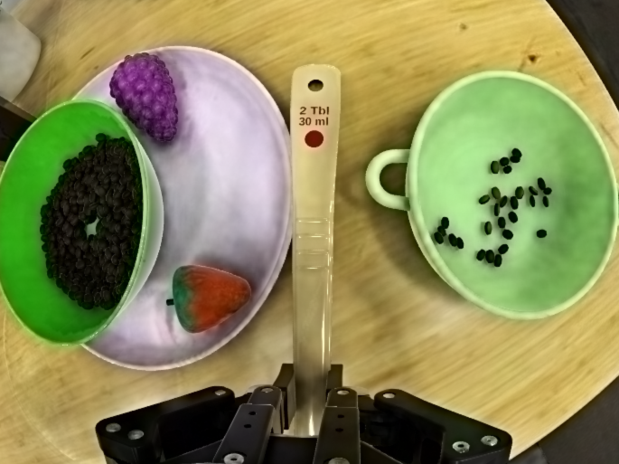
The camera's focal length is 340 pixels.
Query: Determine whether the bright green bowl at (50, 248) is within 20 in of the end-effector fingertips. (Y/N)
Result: Y
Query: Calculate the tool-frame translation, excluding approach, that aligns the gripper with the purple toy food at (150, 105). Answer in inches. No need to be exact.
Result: left 5 in and up 7 in
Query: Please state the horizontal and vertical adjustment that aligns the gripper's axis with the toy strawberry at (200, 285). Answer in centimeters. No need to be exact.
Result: left 7 cm and up 5 cm
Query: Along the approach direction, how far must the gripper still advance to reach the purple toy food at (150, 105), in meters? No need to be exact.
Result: 0.02 m
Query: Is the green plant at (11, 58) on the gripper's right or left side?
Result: left
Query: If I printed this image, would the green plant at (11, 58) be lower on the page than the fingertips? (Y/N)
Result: N
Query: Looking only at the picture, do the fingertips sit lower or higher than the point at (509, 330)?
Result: lower
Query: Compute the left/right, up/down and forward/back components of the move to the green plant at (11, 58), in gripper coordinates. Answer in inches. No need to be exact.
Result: left 13 in, up 11 in and forward 1 in
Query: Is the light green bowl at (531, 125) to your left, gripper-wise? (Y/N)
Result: N
